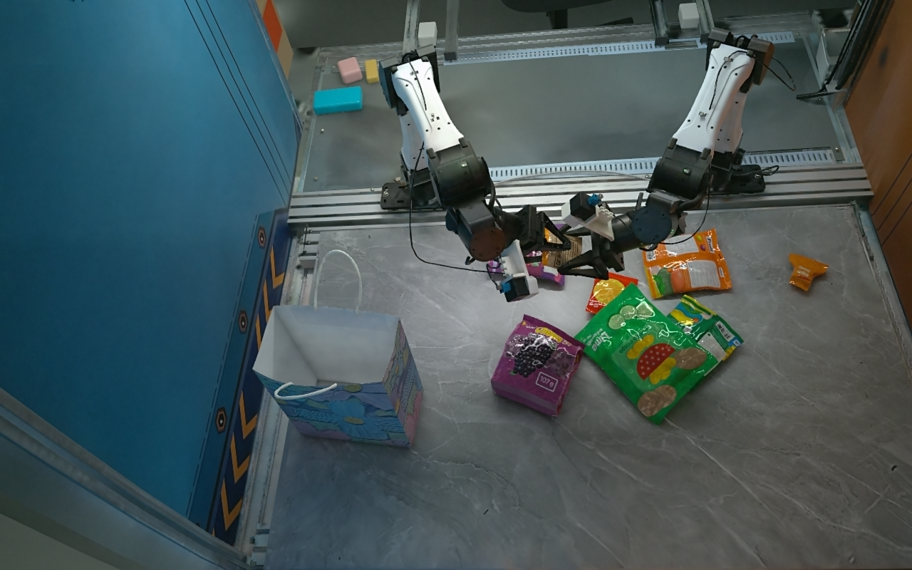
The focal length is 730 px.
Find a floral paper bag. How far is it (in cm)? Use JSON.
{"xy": [343, 370], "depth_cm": 134.9}
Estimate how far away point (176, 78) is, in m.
1.15
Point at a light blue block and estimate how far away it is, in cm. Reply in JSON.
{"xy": [353, 95], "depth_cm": 179.3}
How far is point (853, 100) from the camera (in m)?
1.59
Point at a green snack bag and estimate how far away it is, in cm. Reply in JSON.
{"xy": [630, 355], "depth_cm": 130.6}
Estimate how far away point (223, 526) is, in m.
1.26
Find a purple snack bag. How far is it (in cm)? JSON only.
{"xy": [551, 360], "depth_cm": 130.1}
